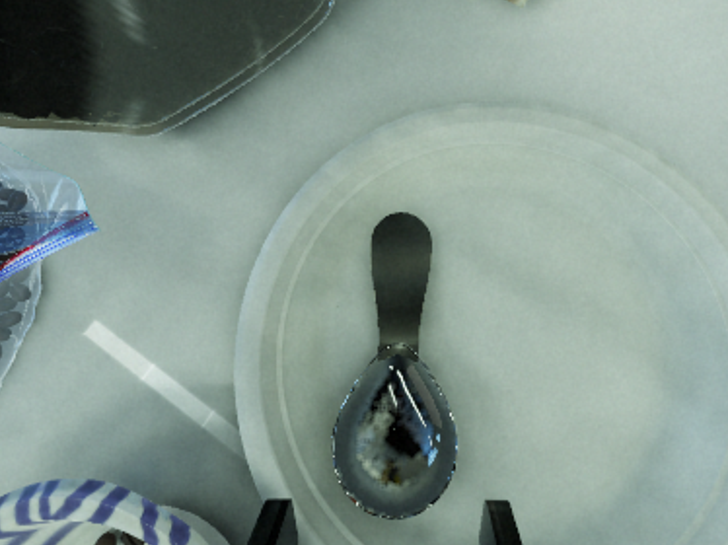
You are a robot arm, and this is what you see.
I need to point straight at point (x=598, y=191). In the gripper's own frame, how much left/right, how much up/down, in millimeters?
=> right 99 mm; up 86 mm
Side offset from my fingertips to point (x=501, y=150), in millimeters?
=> right 53 mm
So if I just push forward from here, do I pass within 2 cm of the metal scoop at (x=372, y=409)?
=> yes
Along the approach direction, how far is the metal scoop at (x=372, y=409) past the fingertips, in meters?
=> 0.038 m
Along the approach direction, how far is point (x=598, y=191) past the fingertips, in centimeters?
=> 8.3 cm
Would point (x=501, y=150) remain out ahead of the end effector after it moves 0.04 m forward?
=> yes
